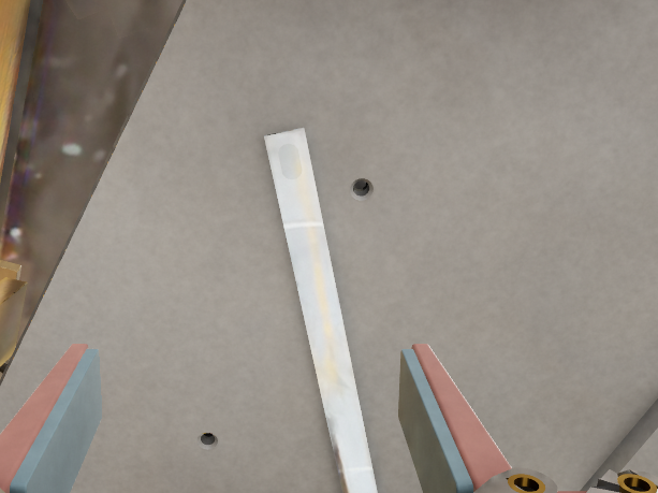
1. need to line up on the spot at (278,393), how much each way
1.1 cm to the right and 12.7 cm down
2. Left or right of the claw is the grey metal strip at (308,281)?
right
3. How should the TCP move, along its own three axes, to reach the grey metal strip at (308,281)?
2.7 cm to the right, 5.1 cm down and 21.1 cm forward
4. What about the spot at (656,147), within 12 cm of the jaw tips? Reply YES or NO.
NO
